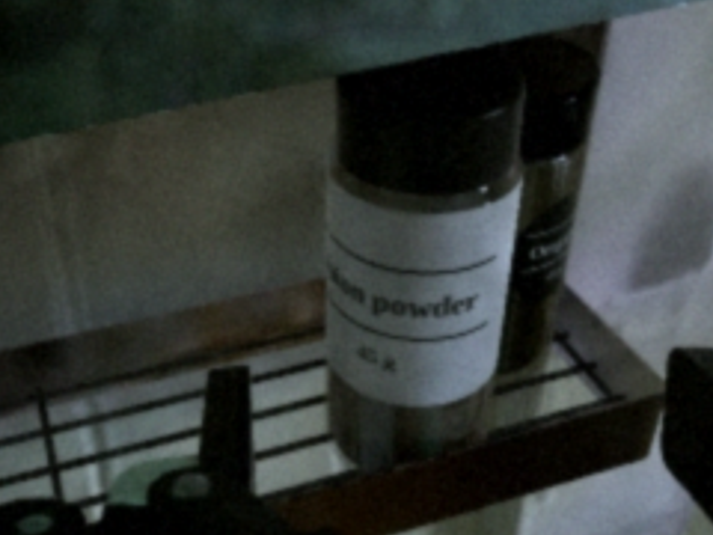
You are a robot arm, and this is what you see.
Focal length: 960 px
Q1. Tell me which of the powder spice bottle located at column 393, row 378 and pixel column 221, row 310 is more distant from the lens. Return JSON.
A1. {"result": "pixel column 221, row 310"}

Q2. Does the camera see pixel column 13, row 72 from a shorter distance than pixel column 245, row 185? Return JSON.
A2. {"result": true}

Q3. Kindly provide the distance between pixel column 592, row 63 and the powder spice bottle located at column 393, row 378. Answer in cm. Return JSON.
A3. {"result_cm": 9.2}

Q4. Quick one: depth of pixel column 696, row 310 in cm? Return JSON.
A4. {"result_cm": 34.0}

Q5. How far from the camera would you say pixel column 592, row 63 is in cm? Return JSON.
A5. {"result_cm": 24.2}

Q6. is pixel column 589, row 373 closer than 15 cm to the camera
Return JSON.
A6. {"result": false}

